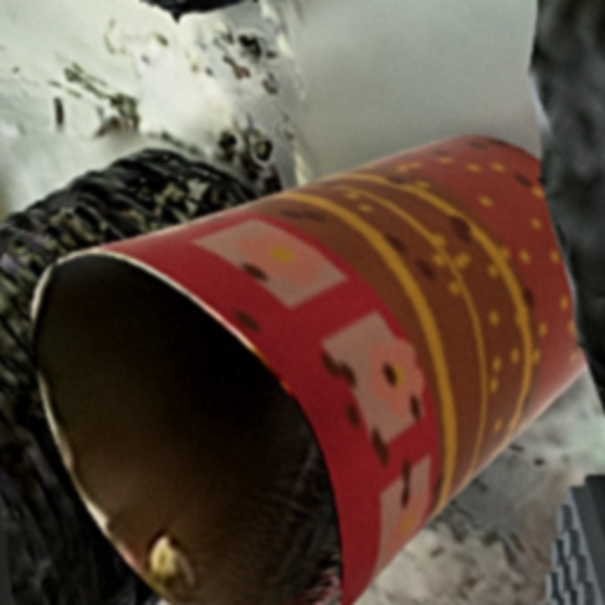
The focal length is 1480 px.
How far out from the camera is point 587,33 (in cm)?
26.9

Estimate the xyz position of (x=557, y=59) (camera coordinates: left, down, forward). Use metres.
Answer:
(-0.046, -0.044, 0.275)

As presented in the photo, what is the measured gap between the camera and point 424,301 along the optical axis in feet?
1.769

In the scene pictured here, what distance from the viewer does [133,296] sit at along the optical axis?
1.972 feet

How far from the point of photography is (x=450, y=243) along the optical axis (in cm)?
56.2

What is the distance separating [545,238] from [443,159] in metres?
0.053

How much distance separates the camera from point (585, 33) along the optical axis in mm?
269

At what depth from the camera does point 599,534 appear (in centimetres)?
15.2

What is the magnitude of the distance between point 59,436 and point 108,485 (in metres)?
0.030

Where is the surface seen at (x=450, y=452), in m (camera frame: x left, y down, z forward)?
(-0.054, 0.055, 0.546)

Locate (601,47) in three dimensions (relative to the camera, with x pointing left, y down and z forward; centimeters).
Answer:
(-5.3, -4.5, 26.8)

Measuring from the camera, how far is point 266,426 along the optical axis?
649 millimetres

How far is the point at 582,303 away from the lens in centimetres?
29.1

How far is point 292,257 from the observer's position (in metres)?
0.529

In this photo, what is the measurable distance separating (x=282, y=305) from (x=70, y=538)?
181 mm
